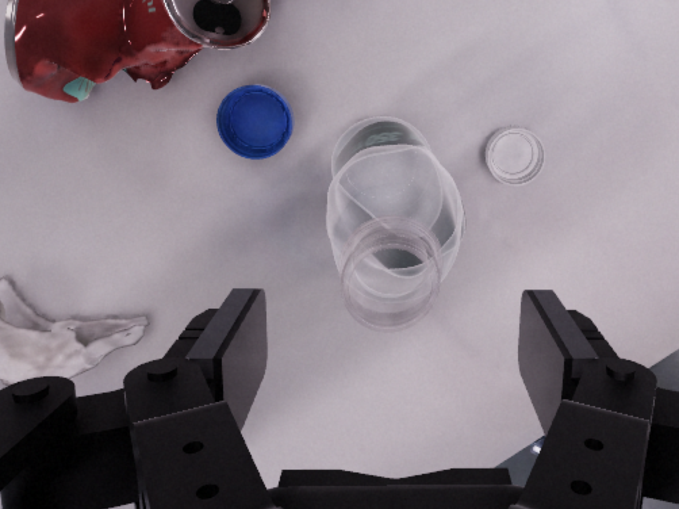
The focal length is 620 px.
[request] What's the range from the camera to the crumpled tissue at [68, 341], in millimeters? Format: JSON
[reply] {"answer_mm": 361}
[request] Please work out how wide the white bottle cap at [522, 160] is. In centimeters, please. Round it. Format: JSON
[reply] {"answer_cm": 3}
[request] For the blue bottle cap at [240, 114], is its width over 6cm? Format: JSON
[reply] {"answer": false}
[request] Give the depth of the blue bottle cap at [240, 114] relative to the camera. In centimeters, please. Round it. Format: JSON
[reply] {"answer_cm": 34}
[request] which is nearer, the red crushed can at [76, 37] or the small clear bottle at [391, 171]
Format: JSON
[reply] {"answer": "small clear bottle"}
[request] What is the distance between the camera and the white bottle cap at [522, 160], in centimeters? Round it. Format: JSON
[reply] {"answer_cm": 35}
